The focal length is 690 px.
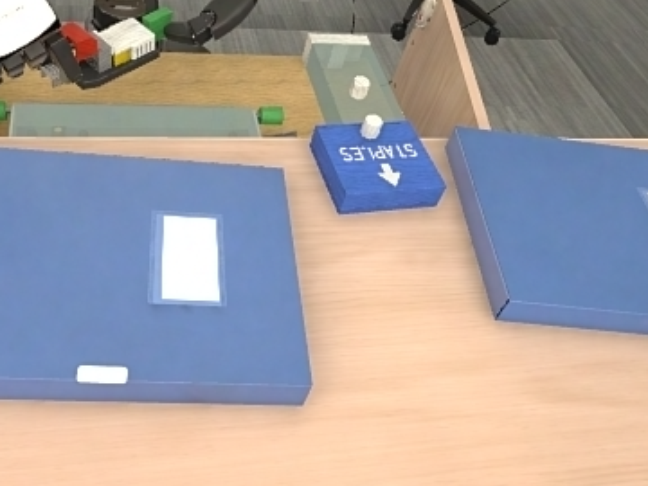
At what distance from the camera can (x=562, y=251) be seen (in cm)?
69.9

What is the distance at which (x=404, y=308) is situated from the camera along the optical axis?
2.141 feet

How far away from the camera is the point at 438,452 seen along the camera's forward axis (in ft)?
1.878

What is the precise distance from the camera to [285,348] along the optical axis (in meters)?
0.550

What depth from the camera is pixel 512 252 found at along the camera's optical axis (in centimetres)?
68.1

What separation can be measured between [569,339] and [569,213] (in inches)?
5.27

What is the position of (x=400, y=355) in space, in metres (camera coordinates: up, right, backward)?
(-0.096, 0.064, -0.620)

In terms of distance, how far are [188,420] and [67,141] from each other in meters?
0.321

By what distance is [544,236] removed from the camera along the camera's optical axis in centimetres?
70.6

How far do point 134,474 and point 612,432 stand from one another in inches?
15.63

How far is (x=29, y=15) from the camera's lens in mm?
534

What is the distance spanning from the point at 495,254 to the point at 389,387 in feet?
0.566

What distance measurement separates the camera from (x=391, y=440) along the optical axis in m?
0.568

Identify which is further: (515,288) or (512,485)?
(515,288)

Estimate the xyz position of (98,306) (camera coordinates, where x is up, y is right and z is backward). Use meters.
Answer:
(-0.050, -0.177, -0.528)

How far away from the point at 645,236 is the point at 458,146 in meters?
0.203

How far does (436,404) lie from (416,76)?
697 millimetres

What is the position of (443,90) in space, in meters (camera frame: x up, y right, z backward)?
(0.225, 0.174, -1.029)

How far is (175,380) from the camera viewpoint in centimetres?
50.8
